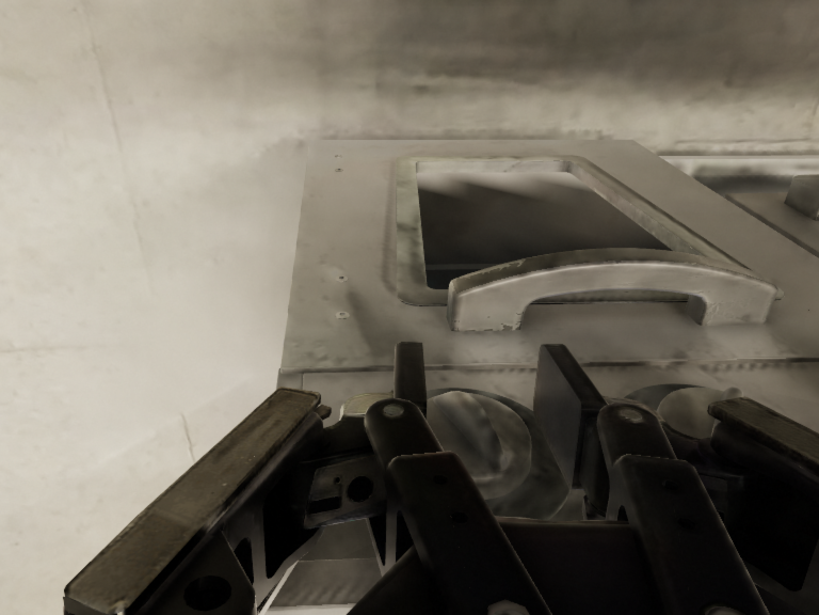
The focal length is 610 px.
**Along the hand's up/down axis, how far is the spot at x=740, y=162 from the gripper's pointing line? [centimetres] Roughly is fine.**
Up: 2 cm.

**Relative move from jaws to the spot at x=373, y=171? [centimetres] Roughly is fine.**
Left: 3 cm, up: 2 cm, forward: 25 cm.

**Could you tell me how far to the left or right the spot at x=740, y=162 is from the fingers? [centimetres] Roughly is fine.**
Right: 25 cm.

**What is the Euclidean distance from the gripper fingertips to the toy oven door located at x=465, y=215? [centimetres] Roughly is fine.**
20 cm.

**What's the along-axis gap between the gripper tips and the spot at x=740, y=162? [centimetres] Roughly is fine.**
34 cm.

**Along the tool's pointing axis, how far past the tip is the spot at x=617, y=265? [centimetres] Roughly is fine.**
6 cm.

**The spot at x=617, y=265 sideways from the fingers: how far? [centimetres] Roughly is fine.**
Right: 6 cm.

